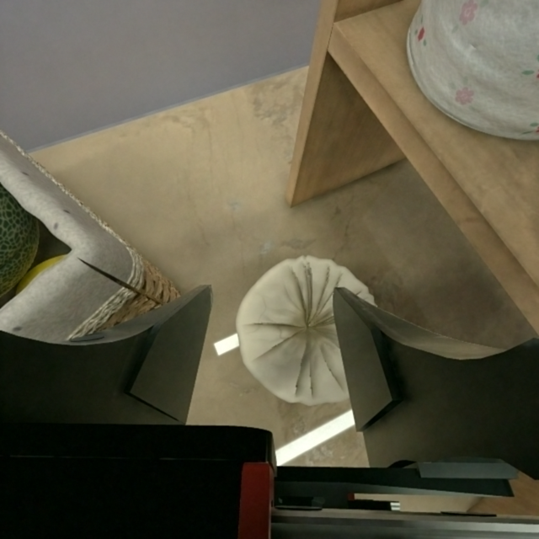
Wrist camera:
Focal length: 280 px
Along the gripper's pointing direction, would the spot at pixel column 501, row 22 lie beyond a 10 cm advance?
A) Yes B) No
B
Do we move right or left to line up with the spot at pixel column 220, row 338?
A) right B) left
B
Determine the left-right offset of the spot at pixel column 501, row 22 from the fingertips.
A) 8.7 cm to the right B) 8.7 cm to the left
A
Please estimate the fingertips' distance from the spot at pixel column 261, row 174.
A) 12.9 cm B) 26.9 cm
B
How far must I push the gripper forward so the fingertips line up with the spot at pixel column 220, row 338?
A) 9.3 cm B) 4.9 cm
B
